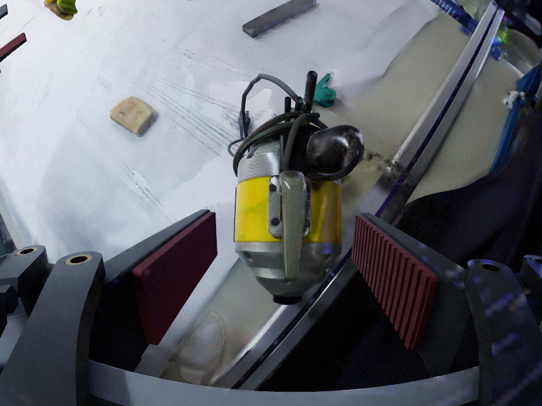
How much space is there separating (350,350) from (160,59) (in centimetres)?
85.1

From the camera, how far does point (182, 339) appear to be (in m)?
0.497

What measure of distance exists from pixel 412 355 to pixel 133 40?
1.102 metres

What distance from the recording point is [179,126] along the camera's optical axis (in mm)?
583

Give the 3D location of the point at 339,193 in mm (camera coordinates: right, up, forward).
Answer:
(68, 10, 262)

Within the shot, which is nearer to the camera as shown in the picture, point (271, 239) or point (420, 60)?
point (271, 239)

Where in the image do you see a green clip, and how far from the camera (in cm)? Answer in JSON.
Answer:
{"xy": [322, 99], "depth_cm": 54.9}

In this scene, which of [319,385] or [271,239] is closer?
[271,239]

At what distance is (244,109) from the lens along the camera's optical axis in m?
0.355

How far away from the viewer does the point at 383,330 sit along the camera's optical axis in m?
0.480

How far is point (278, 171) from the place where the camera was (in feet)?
0.780

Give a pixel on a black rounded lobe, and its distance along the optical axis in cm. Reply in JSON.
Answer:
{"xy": [335, 140], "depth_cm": 19.4}

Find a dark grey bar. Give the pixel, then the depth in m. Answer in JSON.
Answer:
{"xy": [292, 6], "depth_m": 0.620}

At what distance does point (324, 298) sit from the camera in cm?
49.5

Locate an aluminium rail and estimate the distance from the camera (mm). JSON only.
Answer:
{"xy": [281, 332], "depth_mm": 487}

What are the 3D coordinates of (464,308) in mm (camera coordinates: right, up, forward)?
(37, -20, 39)

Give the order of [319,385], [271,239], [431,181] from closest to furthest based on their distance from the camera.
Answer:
[271,239], [319,385], [431,181]

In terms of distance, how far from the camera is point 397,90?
582 millimetres

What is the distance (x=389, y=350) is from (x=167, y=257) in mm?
556

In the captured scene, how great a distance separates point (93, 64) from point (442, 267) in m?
0.967

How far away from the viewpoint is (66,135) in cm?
60.4
